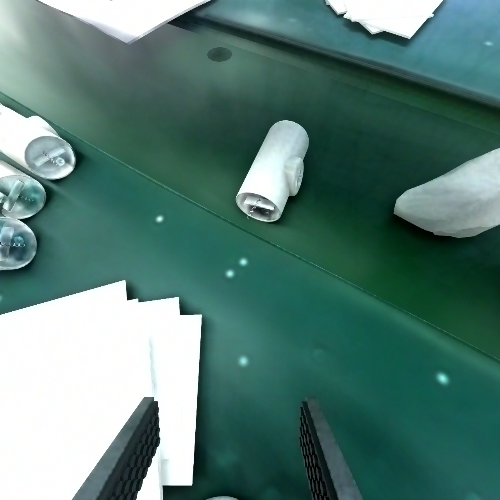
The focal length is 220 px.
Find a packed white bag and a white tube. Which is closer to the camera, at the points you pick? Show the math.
Packed white bag: at (465, 186), depth ≈ 15.3 cm
White tube: at (274, 157), depth ≈ 19.5 cm
Compare the depths: 15.3 < 19.5
Closer to the camera: packed white bag
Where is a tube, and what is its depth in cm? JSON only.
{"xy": [47, 160], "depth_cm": 22.1}
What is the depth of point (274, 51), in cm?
32.6
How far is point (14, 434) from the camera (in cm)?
13.4
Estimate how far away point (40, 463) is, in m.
0.13
